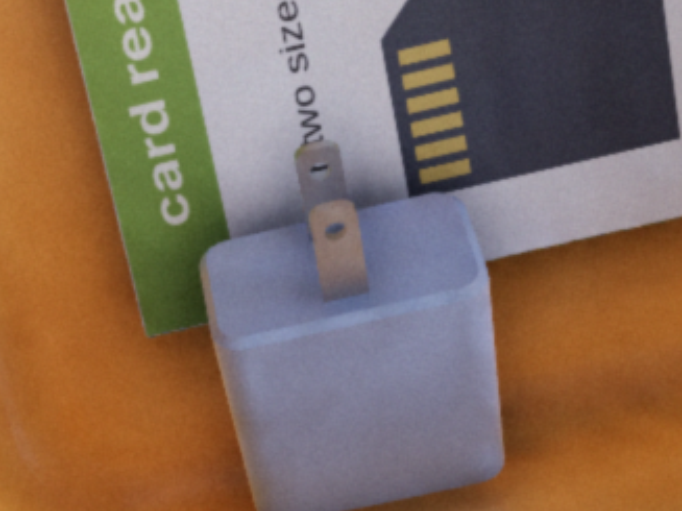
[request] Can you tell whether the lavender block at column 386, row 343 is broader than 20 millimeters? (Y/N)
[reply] Y
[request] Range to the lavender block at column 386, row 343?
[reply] around 23.8 centimeters
